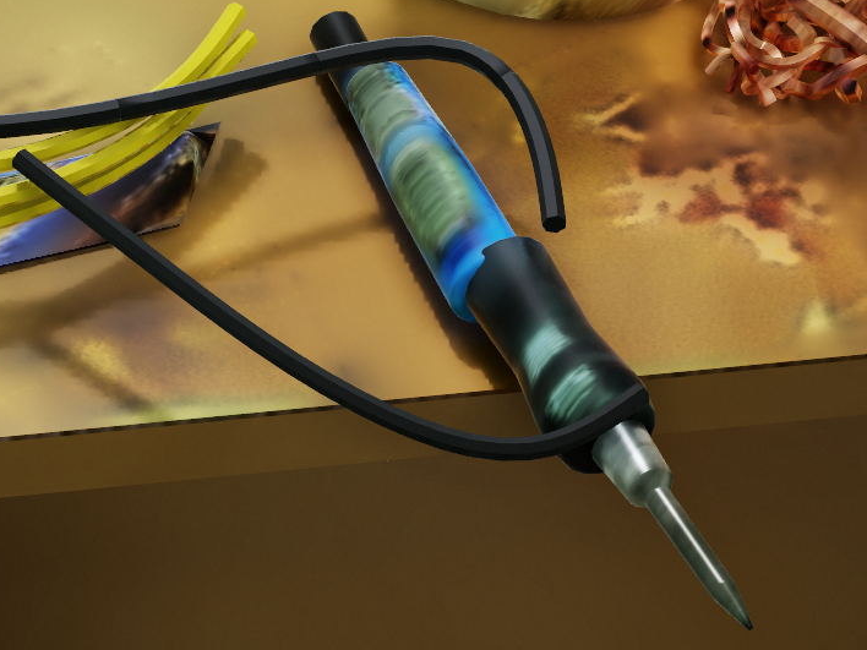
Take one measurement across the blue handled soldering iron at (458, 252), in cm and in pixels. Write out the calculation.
Real size: about 1.8 cm
Edge pixels: (432, 272), (505, 219)
Size in pixels = sqrt((505 - 432)^2 + (272 - 219)^2) = 90 px
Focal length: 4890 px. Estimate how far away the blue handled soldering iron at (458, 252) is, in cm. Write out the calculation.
Distance = focal length * real size / size in pixels = 4890 * 1.8 / 90 = 97.8 cm
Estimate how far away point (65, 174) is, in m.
0.991
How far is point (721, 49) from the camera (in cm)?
103.5
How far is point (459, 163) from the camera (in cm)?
100.1
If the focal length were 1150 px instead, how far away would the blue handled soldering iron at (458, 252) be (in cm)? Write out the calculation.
Distance = focal length * real size / size in pixels = 1150 * 1.8 / 90 = 23.0 cm
